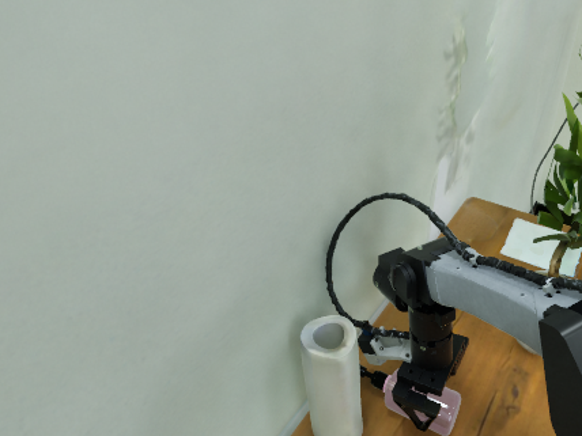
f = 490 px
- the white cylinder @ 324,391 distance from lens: 658 mm
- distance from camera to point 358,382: 679 mm
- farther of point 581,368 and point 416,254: point 416,254
